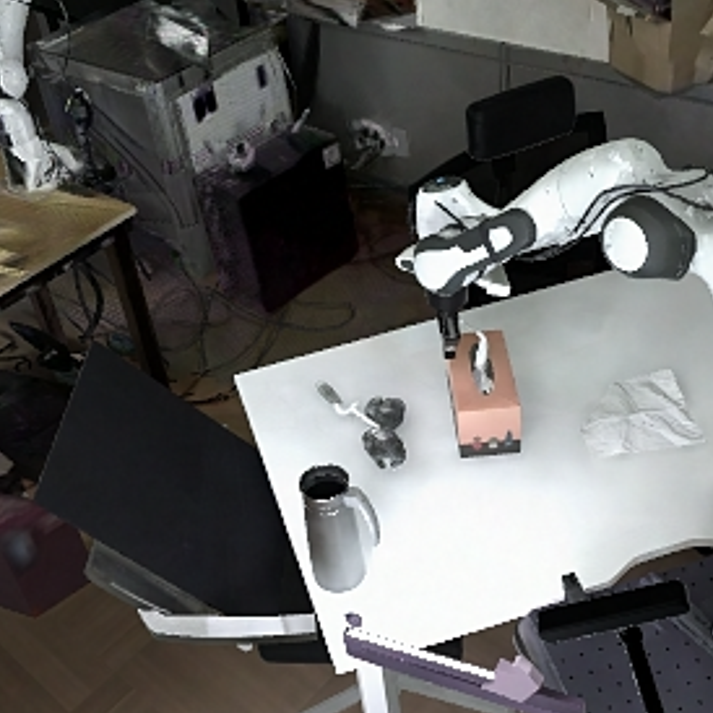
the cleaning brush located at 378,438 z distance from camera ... 1.93 m
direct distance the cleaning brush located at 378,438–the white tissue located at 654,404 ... 0.55 m
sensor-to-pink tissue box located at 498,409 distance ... 1.87 m
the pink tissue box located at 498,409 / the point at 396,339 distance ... 0.44 m
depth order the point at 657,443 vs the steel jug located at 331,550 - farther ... The point at 657,443
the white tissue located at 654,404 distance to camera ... 2.00 m
